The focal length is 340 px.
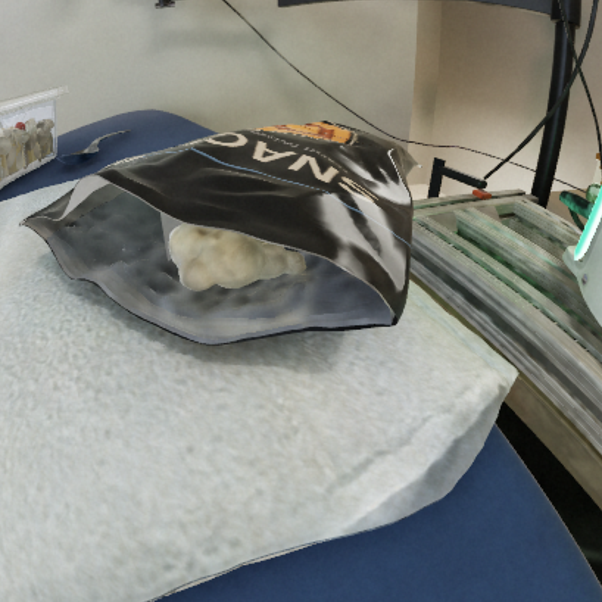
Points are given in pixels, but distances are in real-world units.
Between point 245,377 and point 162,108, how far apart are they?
29.11 inches

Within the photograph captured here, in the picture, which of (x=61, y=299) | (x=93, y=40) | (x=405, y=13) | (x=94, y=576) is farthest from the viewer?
(x=405, y=13)

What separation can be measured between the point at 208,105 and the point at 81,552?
781 millimetres

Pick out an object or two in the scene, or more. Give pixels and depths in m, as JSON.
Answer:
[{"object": "black packet", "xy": [303, 208], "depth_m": 0.061}, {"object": "clear lunchbox", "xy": [34, 111], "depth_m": 0.191}]

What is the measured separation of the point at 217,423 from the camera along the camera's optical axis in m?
0.061

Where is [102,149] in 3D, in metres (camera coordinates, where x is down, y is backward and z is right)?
(-0.144, -0.262, -0.191)

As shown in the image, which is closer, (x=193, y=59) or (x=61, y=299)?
(x=61, y=299)

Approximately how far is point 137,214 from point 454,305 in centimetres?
22.3

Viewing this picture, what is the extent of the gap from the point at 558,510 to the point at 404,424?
23.8 cm

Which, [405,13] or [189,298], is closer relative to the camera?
[189,298]

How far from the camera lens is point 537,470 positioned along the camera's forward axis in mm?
186

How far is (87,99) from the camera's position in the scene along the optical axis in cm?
51.9

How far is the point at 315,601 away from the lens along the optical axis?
0.128 feet

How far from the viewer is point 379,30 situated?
642 millimetres

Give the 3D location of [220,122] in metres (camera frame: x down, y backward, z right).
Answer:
(-0.400, -0.670, -0.181)

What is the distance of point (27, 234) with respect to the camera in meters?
0.115

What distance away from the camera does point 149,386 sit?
6.6 cm

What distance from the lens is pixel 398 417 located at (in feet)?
0.217
